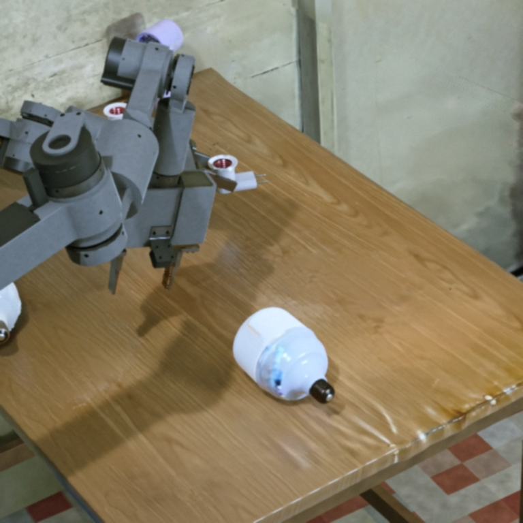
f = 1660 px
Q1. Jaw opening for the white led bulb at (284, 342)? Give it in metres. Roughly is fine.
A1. 0.1 meters wide.

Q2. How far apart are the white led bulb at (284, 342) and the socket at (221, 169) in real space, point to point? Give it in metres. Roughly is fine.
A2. It's about 0.4 meters.

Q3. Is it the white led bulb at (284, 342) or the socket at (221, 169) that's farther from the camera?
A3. The socket is further.

